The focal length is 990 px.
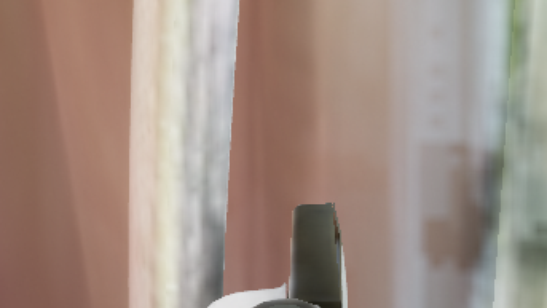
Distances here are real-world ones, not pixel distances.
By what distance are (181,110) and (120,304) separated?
10.85 inches

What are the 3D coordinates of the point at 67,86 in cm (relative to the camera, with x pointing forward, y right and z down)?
(42.3, -8.7, -2.8)

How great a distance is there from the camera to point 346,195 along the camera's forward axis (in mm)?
195

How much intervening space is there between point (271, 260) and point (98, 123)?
0.163 meters

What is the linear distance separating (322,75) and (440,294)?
0.052 metres

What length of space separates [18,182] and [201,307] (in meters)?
0.479

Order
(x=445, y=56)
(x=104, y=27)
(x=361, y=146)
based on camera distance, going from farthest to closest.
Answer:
(x=104, y=27), (x=361, y=146), (x=445, y=56)

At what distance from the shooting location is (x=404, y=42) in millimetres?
165

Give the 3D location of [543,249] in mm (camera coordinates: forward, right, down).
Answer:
(155, 43, 15)

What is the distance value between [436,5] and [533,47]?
0.020 meters

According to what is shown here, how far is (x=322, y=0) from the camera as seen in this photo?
0.624ft

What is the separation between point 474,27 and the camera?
0.146 metres

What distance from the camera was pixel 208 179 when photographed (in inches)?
5.73

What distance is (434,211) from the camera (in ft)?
0.543

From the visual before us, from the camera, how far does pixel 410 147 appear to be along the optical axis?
16.9cm

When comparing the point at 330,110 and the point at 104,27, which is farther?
the point at 104,27

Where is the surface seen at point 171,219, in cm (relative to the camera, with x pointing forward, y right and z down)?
(14.6, -1.5, 1.0)

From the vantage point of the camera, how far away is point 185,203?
0.477 feet

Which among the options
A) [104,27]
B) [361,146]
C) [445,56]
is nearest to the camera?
[445,56]

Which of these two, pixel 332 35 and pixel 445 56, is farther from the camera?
pixel 332 35

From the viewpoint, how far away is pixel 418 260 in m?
0.173

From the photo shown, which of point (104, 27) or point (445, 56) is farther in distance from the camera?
point (104, 27)

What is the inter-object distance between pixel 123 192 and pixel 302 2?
0.182 metres
